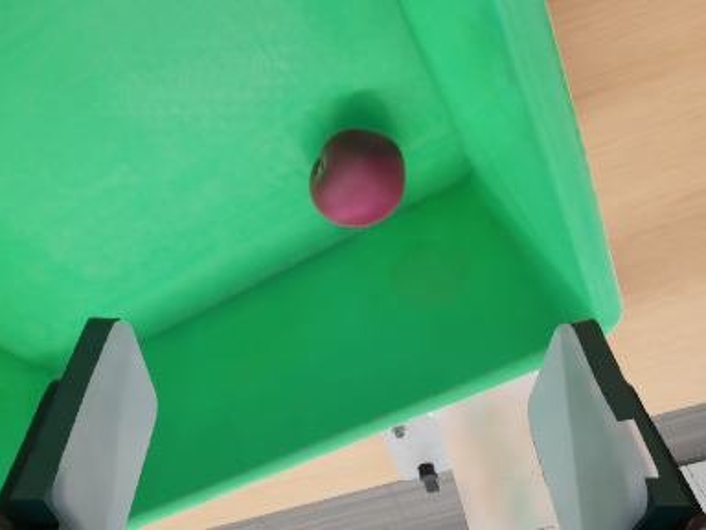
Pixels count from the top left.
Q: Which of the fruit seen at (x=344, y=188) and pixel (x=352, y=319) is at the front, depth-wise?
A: the fruit seen at (x=344, y=188)
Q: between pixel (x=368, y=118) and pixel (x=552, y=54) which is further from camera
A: pixel (x=368, y=118)
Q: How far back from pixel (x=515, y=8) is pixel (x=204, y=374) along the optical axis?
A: approximately 0.219 metres
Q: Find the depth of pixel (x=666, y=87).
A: approximately 0.339 metres
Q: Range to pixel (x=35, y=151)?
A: approximately 0.295 metres
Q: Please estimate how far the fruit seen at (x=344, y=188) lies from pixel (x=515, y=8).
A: approximately 0.144 metres
